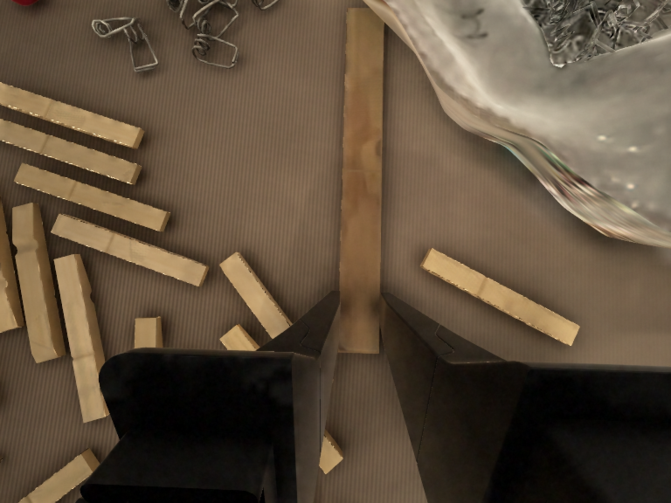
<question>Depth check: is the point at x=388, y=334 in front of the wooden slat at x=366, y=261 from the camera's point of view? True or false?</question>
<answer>true</answer>
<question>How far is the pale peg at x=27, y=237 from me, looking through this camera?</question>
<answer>In this image, the depth of the pale peg at x=27, y=237 is roughly 10.8cm.</answer>
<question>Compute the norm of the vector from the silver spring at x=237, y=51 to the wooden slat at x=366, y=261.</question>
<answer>Measured in 3D, the distance from the silver spring at x=237, y=51 to the wooden slat at x=366, y=261 is 12.3cm.</answer>
